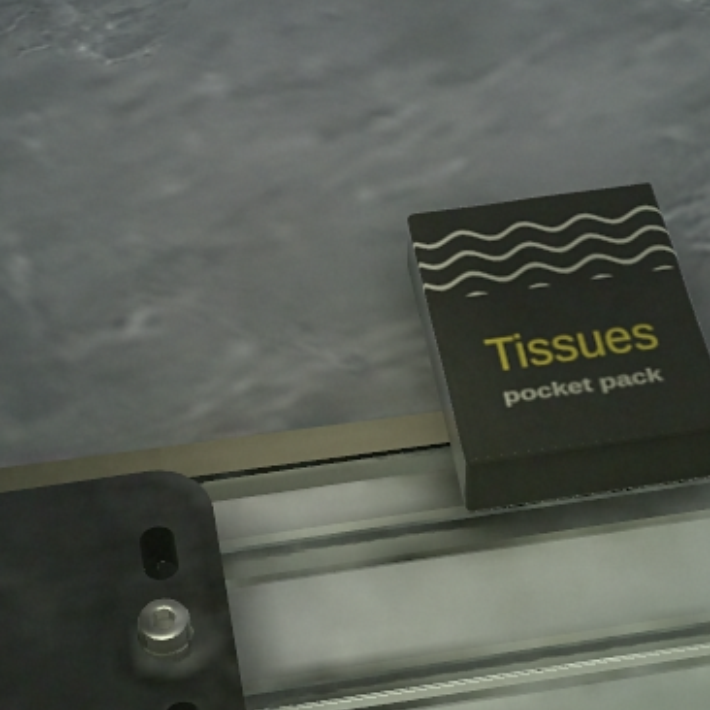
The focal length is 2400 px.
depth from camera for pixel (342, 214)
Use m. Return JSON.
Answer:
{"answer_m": 0.470}
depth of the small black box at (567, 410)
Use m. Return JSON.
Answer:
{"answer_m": 0.414}
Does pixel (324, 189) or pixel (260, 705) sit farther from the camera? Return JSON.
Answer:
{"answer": "pixel (324, 189)"}
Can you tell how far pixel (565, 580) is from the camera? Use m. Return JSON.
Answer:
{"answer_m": 0.417}
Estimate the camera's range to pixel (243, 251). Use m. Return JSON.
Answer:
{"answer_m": 0.464}
